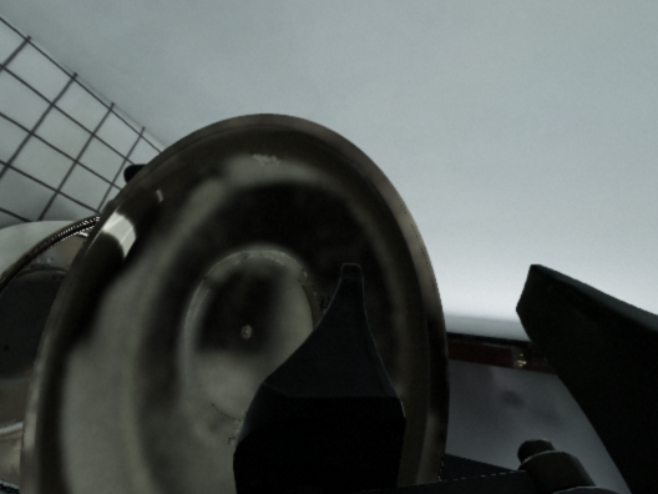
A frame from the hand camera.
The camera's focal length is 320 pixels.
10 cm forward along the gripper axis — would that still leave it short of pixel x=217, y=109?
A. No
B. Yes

B.

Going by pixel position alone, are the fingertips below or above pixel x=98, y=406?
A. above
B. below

A.

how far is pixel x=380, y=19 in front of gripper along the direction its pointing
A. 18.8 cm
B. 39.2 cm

A.

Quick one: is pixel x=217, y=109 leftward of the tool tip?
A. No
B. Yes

B.

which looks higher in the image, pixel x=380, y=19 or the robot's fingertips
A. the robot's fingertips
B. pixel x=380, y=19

B.

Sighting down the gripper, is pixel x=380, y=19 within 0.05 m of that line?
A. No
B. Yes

A.

